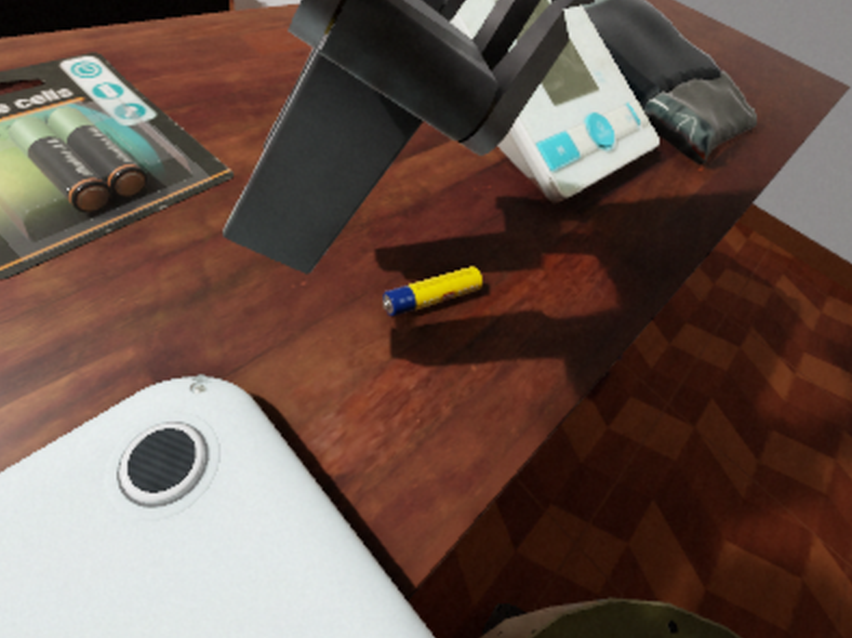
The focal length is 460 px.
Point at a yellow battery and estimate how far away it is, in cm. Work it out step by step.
Position in the image: (433, 290)
Edge pixels: (382, 306), (482, 275)
Size in pixels = √((482 − 382)² + (306 − 275)²) = 105 px
True size ≈ 4.5 cm
Depth = focal length × true size / size in pixels = 460 × 4.5 / 105 = 19.7 cm
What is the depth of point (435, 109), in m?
0.065
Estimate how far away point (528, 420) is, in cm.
16.7
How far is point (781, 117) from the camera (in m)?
0.409
